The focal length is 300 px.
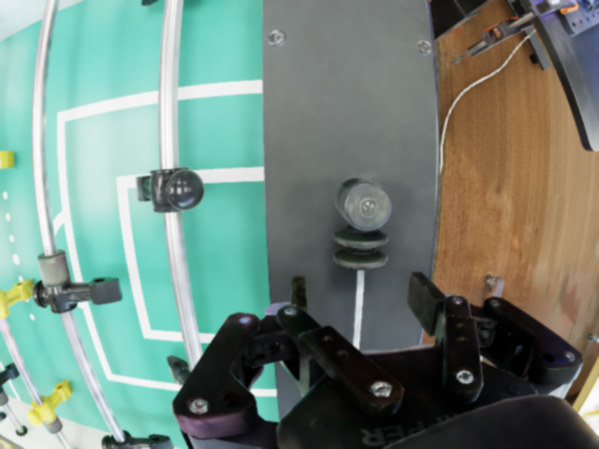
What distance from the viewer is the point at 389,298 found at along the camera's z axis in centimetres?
20.1

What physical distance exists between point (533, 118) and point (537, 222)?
0.48 metres

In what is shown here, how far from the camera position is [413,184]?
18.5cm

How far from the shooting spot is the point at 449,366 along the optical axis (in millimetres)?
75

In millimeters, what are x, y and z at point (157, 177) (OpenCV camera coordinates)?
(-105, -35, 203)

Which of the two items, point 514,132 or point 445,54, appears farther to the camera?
point 514,132

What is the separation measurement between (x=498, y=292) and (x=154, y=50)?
4.429 ft

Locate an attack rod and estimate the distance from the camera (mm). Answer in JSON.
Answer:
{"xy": [39, 411], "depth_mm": 265}

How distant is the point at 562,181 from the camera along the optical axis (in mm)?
1068

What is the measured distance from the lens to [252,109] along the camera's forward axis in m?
0.28

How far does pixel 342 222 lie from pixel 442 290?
1159 mm

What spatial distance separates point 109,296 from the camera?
0.823 feet

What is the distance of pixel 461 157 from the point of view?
103.4cm

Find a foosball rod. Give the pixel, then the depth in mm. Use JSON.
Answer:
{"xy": [182, 185], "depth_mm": 193}

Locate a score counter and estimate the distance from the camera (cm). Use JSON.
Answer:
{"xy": [360, 211], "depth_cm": 15.4}

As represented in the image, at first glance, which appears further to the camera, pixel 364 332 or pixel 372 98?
pixel 364 332

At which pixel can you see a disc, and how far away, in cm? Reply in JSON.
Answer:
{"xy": [368, 242], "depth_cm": 15.6}

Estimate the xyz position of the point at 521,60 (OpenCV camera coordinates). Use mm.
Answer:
(992, -733, 942)

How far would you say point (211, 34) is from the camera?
26.1 centimetres

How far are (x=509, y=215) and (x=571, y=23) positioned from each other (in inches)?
42.54

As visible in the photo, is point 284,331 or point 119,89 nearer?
point 284,331
